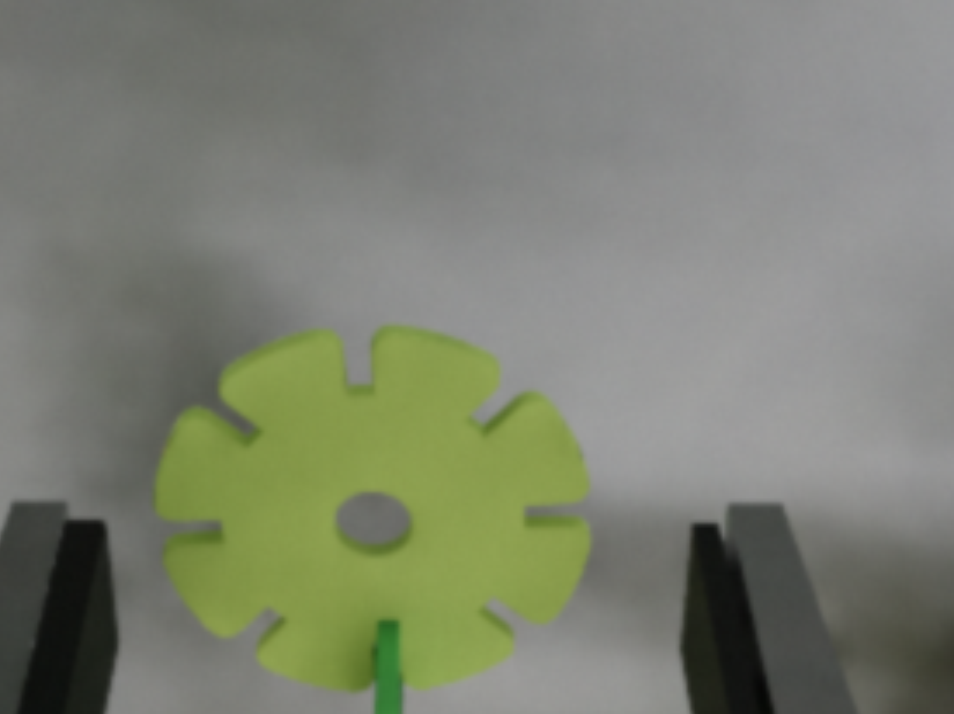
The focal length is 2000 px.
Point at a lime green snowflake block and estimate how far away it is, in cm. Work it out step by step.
Pixel: (310, 559)
Edges: (163, 518), (578, 500)
Apparent span = √((578 - 163)² + (518 - 500)²) = 415 px
Real span ≈ 3.1 cm
Depth = focal length × real span / apparent span = 2000 × 3.1 / 415 = 14.9 cm
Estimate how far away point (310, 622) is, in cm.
15.4
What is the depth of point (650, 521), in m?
0.239
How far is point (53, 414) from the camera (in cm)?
20.4
